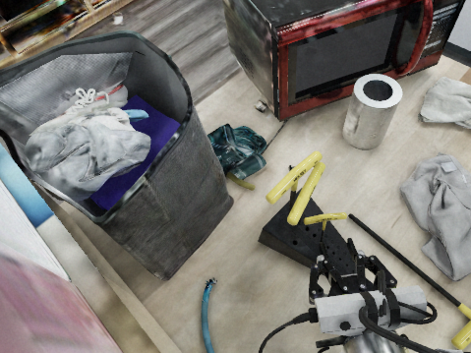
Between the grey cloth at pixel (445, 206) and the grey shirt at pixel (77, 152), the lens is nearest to the grey shirt.
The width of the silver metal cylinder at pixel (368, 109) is 0.097 metres.
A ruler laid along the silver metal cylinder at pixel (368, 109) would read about 0.181 metres.
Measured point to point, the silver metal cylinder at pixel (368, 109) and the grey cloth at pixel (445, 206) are 0.248 metres apart.
